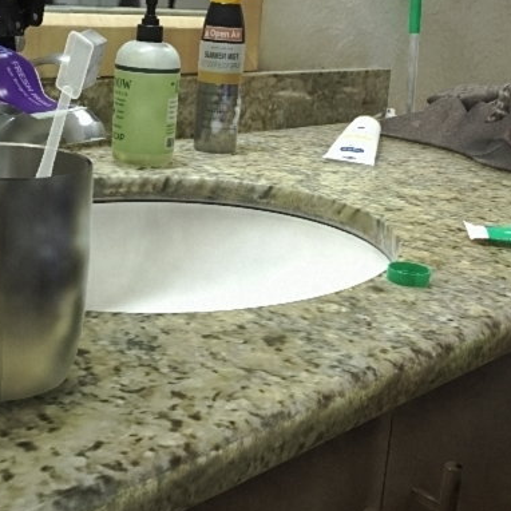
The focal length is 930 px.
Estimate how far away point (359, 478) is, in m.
0.572
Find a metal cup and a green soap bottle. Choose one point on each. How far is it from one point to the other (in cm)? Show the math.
Metal cup: pixel (11, 297), depth: about 41.4 cm
Green soap bottle: pixel (146, 145), depth: about 95.6 cm
Difference in the image plane: about 10.2 cm
Depth difference = 95.6 - 41.4 = 54.2 cm
Distance = sqrt(difference in the image plane^2 + depth difference^2) = sqrt(10.2^2 + 54.2^2) = 55.2 cm
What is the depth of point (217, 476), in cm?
41.9
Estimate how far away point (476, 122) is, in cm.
120.4
